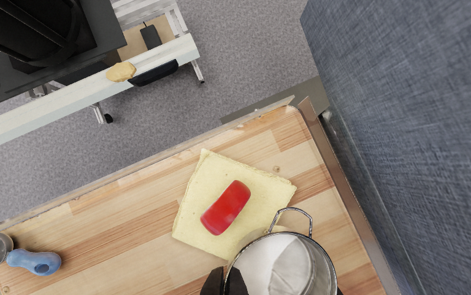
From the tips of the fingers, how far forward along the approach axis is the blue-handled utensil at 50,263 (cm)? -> approx. 3 cm
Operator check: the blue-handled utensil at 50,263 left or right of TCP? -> left
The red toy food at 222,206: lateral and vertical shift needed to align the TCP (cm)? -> left: 0 cm, then up: 6 cm
